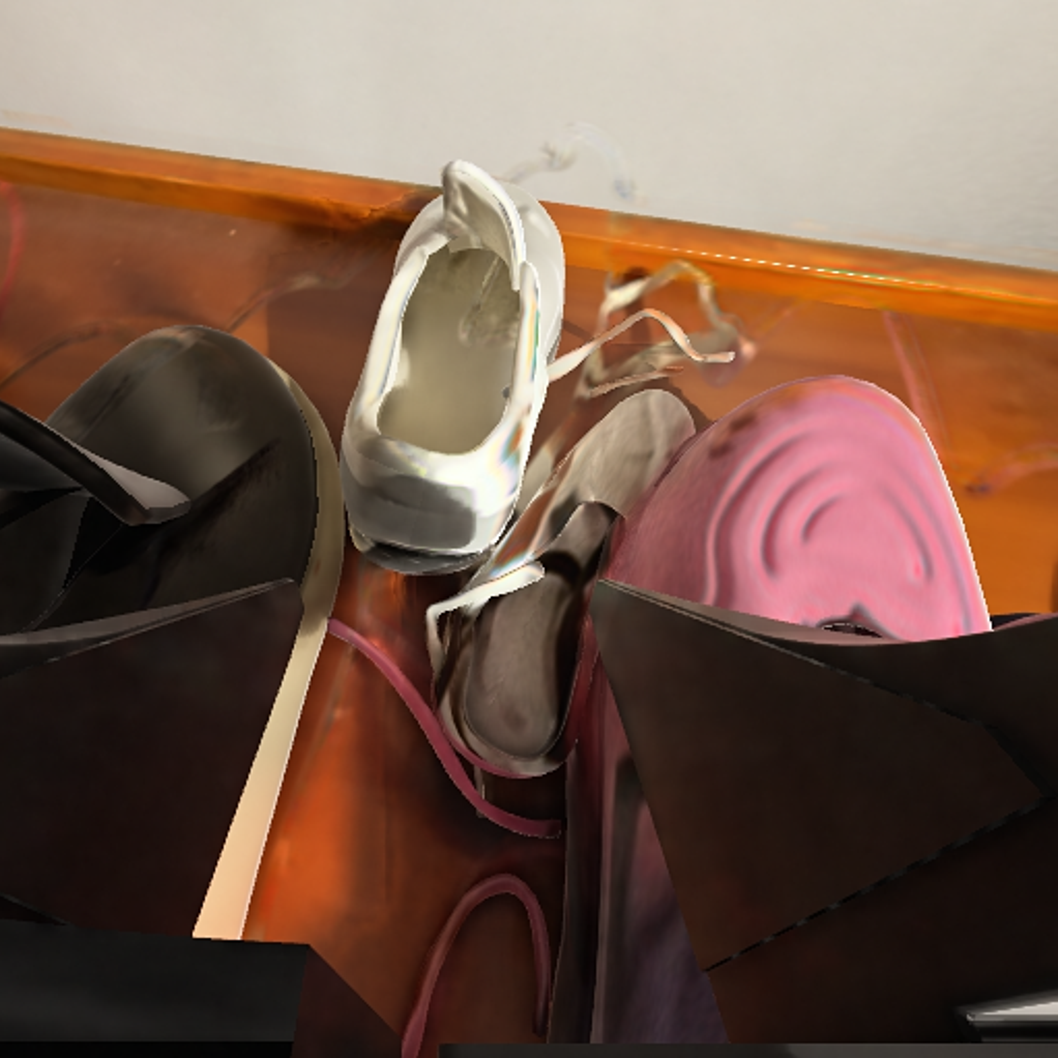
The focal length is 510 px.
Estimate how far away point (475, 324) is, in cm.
25.5
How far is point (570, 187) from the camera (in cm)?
35.2
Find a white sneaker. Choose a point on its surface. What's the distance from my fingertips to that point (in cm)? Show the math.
Where the fingertips would meet: at (446, 594), depth ≈ 12.7 cm
White sneaker: at (442, 390), depth ≈ 23.4 cm
Forward = object depth - fingertip depth = 23.4 - 12.7 = 10.7 cm
Right of the fingertips ≈ -0.4 cm
Down from the fingertips ≈ -7.6 cm
Total distance = √(forward² + right² + down²) = √(10.7² + (-0.4)² + (-7.6)²) = 13.1 cm
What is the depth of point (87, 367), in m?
0.27
